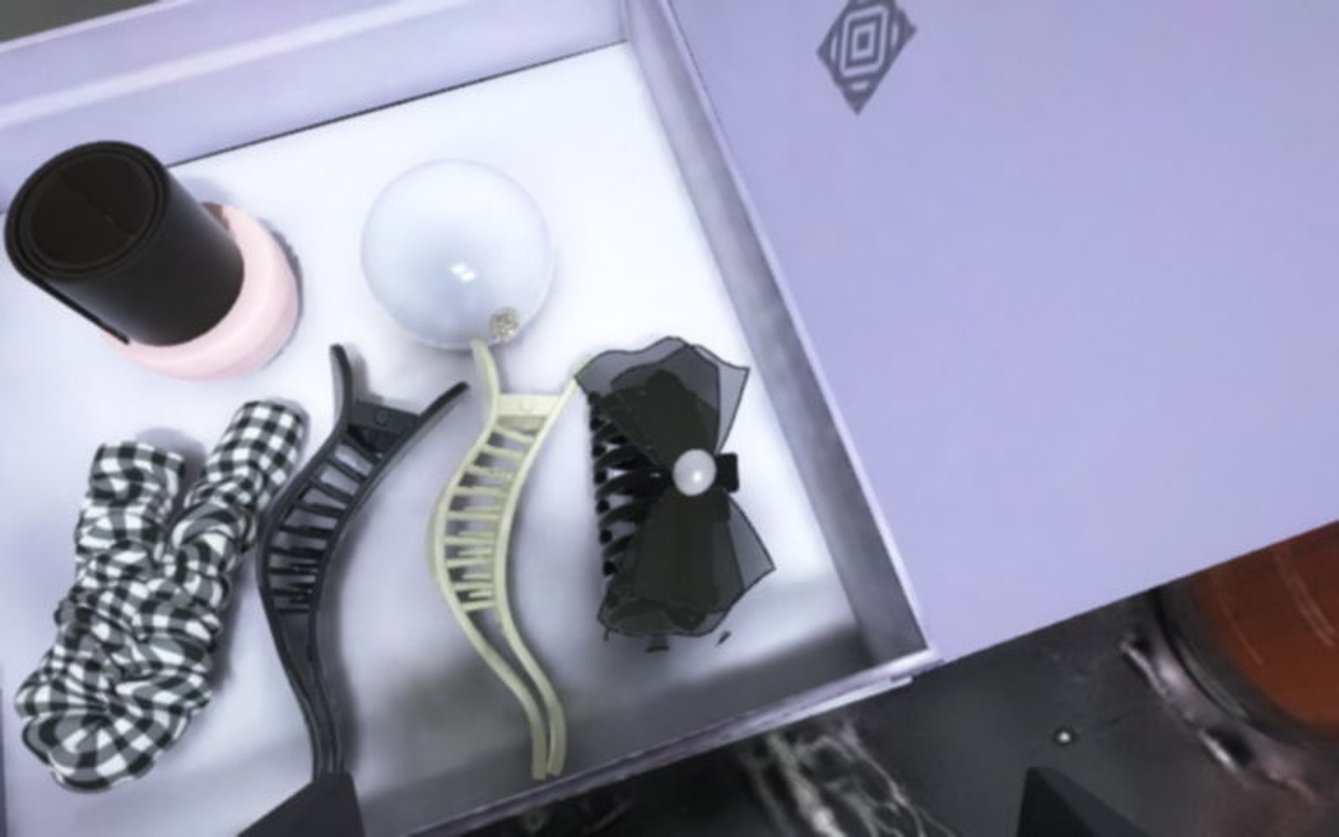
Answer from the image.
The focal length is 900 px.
1. Can you estimate how wide the glossy sphere at (x=496, y=269) actually is? Tell me briefly.
5.0 cm wide.
